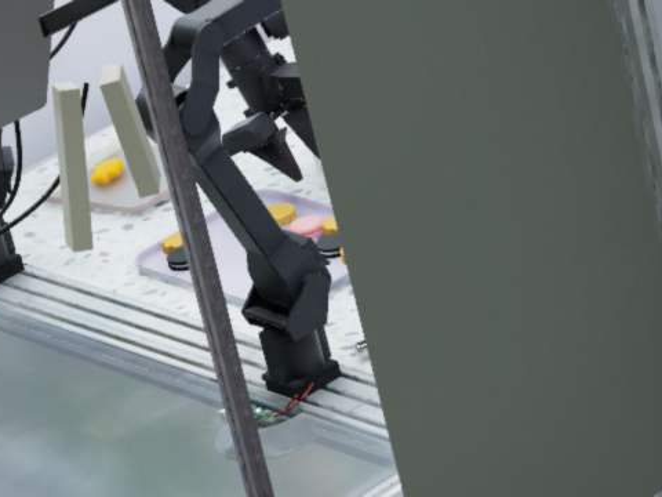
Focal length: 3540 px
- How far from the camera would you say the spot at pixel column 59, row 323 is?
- 418 cm
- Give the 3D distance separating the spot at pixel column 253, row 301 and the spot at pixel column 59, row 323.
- 39 cm
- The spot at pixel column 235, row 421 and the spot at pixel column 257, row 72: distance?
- 89 cm
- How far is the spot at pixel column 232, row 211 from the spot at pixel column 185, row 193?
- 42 cm
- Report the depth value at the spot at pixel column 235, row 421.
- 345 cm
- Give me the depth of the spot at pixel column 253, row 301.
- 387 cm
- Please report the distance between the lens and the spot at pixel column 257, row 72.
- 426 cm
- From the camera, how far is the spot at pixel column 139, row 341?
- 408 cm
